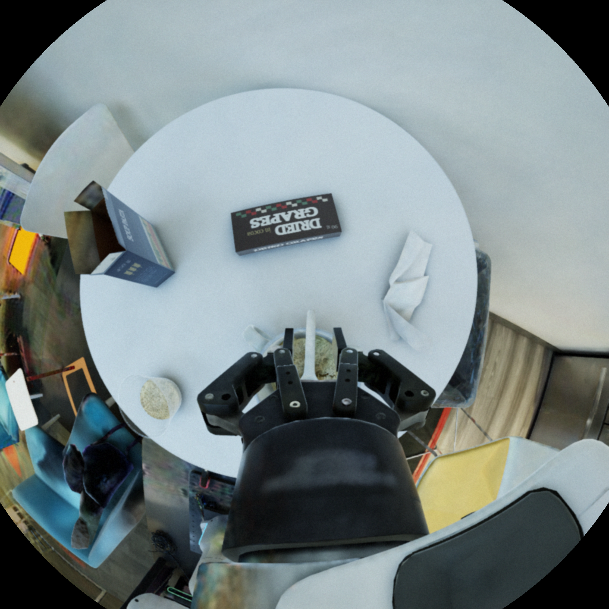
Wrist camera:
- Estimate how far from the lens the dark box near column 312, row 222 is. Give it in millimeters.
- It's 346 mm away.
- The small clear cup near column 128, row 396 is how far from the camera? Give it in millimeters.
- The camera is 290 mm from the small clear cup near column 128, row 396.
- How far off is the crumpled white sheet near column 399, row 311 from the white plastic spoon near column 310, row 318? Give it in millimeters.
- Around 168 mm.
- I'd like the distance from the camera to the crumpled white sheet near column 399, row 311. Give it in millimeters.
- Its depth is about 353 mm.
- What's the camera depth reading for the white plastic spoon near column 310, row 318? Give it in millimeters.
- 253 mm from the camera.
